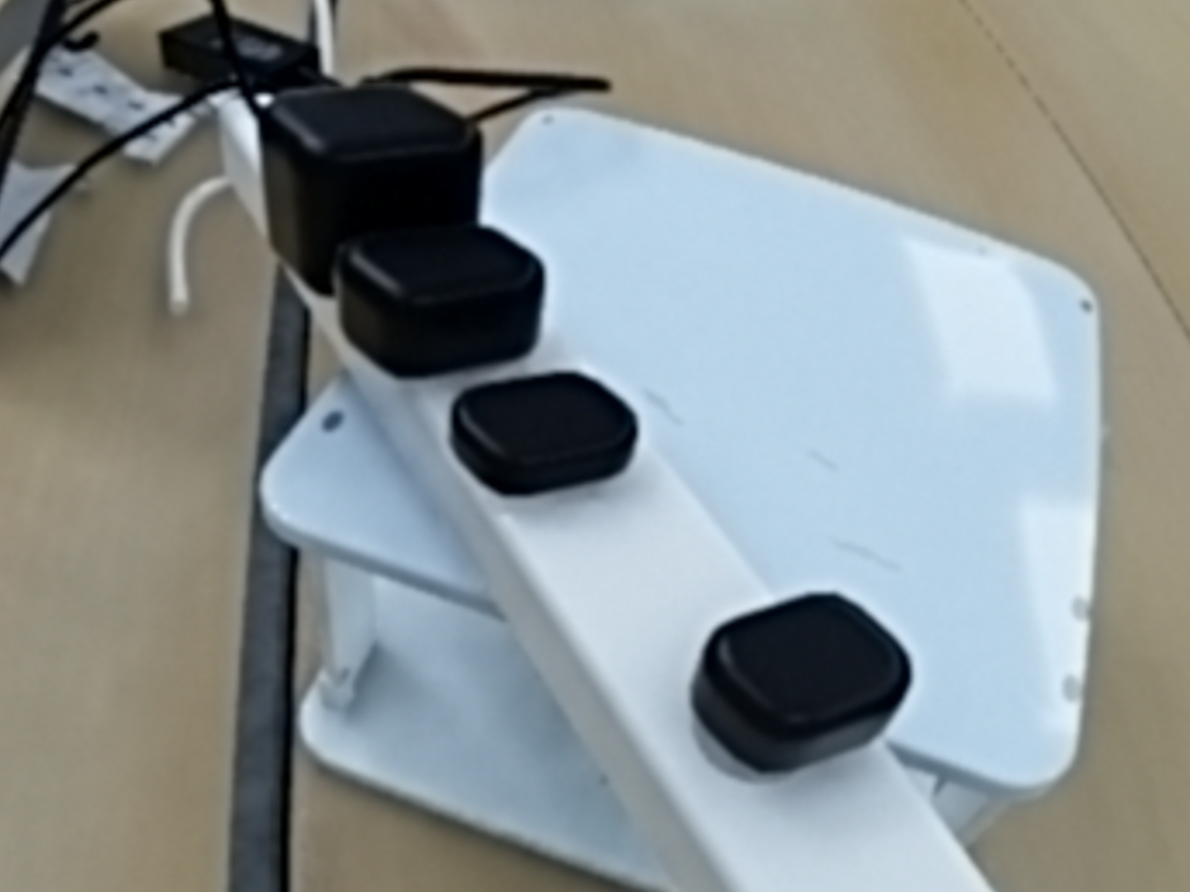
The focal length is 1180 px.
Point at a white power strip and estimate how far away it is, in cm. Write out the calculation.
Position in the image: (607, 627)
Edges: (560, 708), (760, 583)
Apparent span = sqrt((760 - 560)^2 + (708 - 583)^2) = 236 px
True span ≈ 5.8 cm
Distance = focal length * true span / apparent span = 1180 * 5.8 / 236 = 29.0 cm
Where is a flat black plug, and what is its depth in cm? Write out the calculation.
Position in the image: (544, 420)
Edges: (449, 449), (639, 417)
Apparent span = sqrt((639 - 449)^2 + (449 - 417)^2) = 193 px
True span ≈ 4.8 cm
Distance = focal length * true span / apparent span = 1180 * 4.8 / 193 = 29.3 cm
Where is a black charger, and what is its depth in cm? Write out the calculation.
Position in the image: (409, 333)
Edges: (336, 309), (545, 293)
Apparent span = sqrt((545 - 336)^2 + (309 - 293)^2) = 210 px
True span ≈ 5.6 cm
Distance = focal length * true span / apparent span = 1180 * 5.6 / 210 = 31.5 cm
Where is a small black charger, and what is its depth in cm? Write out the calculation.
Position in the image: (769, 665)
Edges: (695, 717), (906, 647)
Apparent span = sqrt((906 - 695)^2 + (717 - 647)^2) = 222 px
True span ≈ 4.8 cm
Distance = focal length * true span / apparent span = 1180 * 4.8 / 222 = 25.5 cm
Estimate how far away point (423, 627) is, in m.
0.48
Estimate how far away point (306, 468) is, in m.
0.34
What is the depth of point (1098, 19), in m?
0.92
